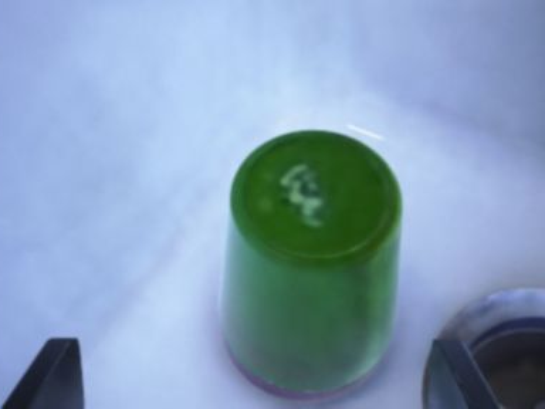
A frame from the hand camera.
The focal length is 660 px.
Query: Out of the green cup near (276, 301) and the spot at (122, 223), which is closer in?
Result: The green cup near (276, 301).
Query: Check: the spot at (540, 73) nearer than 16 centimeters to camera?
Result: No.
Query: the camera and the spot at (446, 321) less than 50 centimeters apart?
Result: Yes.
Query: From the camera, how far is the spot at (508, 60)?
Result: 30.1 centimeters.
